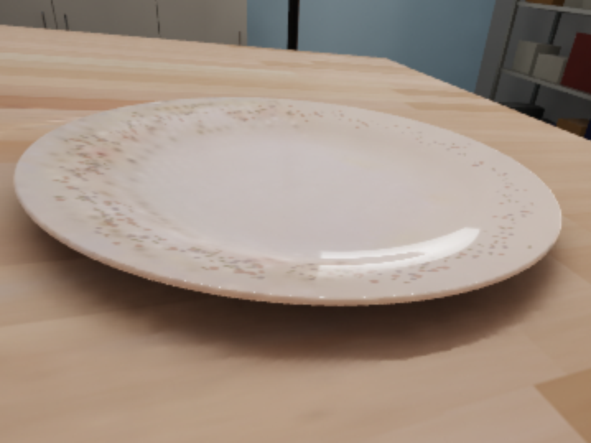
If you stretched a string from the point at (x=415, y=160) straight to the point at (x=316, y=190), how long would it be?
Roughly 8.6 centimetres in a straight line.
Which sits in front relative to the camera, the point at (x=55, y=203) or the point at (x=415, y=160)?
The point at (x=55, y=203) is nearer the lens.
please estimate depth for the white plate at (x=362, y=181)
Looks like 25.6 centimetres.
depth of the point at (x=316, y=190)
It's about 24.1 centimetres away.
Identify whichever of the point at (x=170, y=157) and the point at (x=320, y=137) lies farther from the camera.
I'd go with the point at (x=320, y=137).
